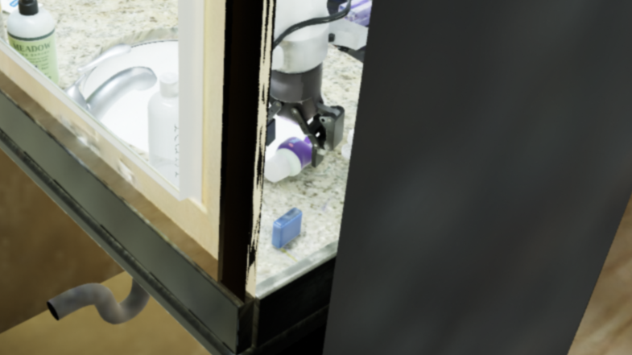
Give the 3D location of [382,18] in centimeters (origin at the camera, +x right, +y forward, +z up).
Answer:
(4.7, 63.9, 11.3)

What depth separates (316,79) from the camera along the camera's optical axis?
1121mm

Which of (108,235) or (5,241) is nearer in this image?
(108,235)

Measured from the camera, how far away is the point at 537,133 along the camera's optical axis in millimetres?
928

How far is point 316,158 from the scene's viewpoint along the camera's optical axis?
1204mm

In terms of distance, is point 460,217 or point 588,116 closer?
point 460,217

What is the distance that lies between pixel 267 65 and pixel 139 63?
32.71 inches

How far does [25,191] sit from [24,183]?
0.067 ft

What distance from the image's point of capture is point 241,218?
0.87 m

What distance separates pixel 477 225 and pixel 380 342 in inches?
6.27

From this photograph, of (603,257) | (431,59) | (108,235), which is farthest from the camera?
(603,257)

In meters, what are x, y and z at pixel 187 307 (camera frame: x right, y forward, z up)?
(-0.147, 1.019, -0.150)

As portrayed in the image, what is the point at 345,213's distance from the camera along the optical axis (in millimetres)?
742

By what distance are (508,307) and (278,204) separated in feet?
1.06

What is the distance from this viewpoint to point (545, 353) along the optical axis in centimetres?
137.0

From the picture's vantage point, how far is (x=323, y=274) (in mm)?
1006

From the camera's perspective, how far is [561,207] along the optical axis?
1090 millimetres

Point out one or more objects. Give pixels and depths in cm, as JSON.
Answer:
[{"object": "blue floss box", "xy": [282, 233], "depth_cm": 110.0}]
